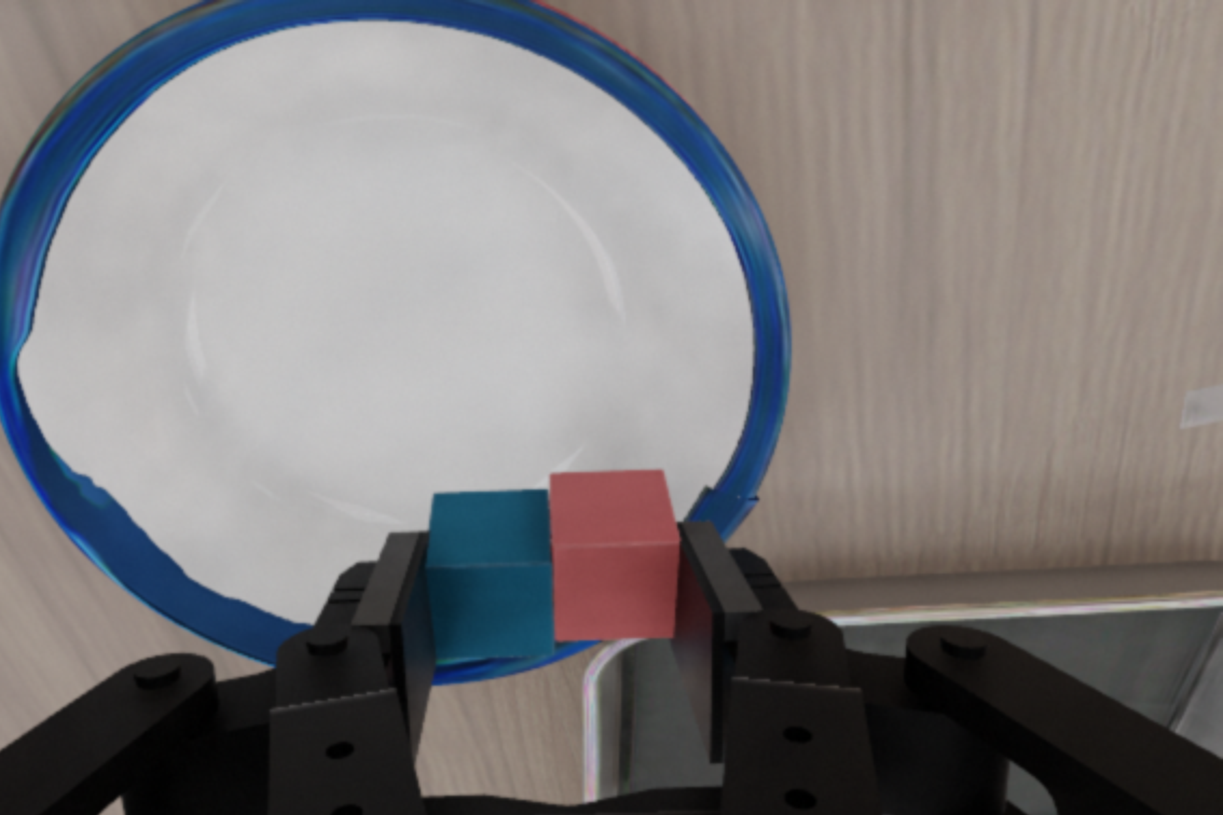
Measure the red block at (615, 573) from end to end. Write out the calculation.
Actual span ~ 2.8 cm
Opposite edges: (612, 470), (618, 639)
Span in pixels = sqrt((618 - 612)**2 + (639 - 470)**2) = 169 px
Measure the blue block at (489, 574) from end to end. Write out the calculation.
Actual span ~ 2.8 cm
Opposite edges: (486, 492), (492, 657)
Span in pixels = sqrt((492 - 486)**2 + (657 - 492)**2) = 165 px
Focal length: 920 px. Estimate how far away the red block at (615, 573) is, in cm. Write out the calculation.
Distance = focal length * actual span / span in pixels = 920 * 2.8 / 169 = 15.2 cm
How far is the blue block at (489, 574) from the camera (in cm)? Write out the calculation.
Distance = focal length * actual span / span in pixels = 920 * 2.8 / 165 = 15.6 cm
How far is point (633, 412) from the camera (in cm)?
20.0
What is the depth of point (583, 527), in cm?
14.5
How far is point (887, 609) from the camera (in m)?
0.219
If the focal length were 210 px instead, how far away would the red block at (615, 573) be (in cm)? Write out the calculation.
Distance = focal length * actual span / span in pixels = 210 * 2.8 / 169 = 3.5 cm
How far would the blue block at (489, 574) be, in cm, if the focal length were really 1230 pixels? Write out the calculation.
Distance = focal length * actual span / span in pixels = 1230 * 2.8 / 165 = 20.9 cm
